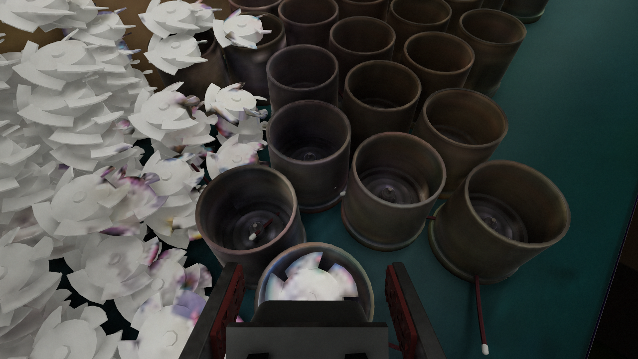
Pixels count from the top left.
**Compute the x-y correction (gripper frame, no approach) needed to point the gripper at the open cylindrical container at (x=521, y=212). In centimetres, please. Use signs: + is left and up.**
[-13.9, 0.1]

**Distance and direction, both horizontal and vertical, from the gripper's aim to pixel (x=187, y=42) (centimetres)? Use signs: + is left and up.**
[10.2, 11.0]

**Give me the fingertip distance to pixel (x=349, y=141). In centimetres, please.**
9.3

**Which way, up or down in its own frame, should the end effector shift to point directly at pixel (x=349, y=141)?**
up

